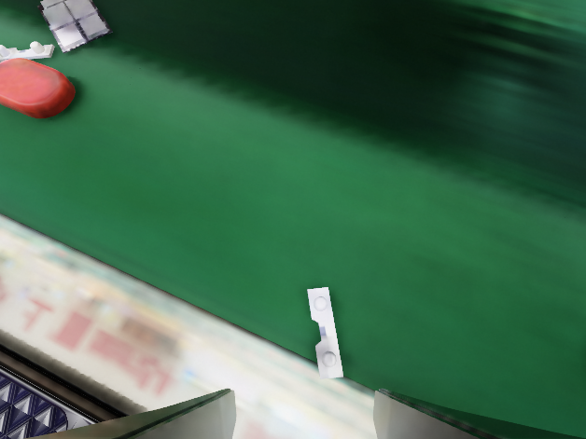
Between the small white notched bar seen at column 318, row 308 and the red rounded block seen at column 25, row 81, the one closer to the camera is the small white notched bar.
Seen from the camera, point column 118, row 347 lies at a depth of 6.1 in.
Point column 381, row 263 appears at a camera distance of 6.5 in.
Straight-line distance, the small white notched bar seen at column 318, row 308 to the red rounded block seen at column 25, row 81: 9.3 in.
